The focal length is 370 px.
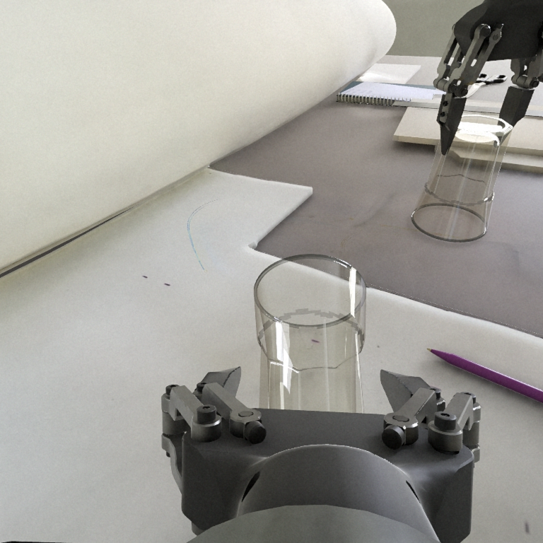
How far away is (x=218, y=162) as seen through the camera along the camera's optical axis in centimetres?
63.1

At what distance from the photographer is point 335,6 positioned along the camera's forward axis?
0.710m

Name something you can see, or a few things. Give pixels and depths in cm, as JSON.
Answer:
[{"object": "book", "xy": [386, 102], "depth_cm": 83.5}, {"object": "drinking glass", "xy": [319, 363], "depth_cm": 21.0}, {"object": "purple pen", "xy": [470, 364], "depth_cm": 27.3}]

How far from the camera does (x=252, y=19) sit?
493 millimetres

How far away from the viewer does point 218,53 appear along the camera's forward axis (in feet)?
1.442

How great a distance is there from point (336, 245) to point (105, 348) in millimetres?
266

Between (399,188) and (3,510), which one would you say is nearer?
(3,510)

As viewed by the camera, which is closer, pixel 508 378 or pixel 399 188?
pixel 508 378

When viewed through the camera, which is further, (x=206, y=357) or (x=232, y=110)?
(x=232, y=110)

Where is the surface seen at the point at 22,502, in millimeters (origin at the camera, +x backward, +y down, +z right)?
(-221, 140, -151)

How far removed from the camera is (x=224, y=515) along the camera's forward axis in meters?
0.103

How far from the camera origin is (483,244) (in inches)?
16.50

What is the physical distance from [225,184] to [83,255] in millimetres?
221

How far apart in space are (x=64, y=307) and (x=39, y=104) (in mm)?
177

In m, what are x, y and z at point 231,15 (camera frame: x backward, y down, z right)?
(-0.458, -0.321, -0.050)

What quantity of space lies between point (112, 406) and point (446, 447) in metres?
0.236

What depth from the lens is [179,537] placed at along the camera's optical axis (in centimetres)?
20.4

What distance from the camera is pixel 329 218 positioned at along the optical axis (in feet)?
1.565
